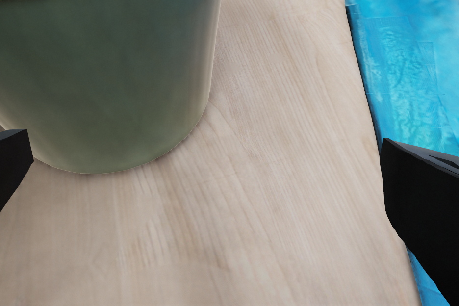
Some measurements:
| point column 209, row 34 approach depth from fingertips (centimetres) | 16 |
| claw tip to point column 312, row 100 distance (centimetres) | 25 |
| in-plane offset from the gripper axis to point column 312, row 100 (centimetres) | right 9; down 7 |
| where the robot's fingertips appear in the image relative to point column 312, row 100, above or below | below |
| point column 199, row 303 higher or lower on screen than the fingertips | lower |
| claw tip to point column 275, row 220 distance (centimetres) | 19 |
